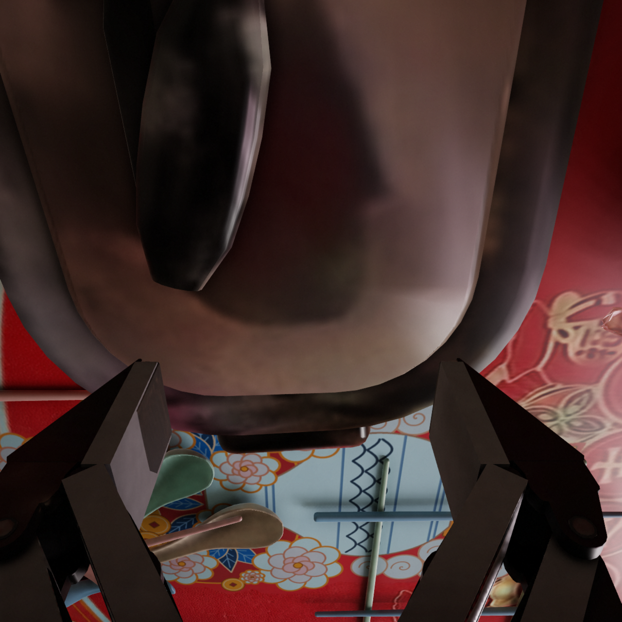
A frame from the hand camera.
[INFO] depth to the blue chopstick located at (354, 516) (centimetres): 35.1
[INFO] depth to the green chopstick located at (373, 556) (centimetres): 38.3
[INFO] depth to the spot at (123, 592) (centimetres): 7.9
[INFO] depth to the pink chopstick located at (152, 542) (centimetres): 34.8
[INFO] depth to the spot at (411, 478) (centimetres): 34.5
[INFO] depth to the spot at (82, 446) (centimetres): 10.7
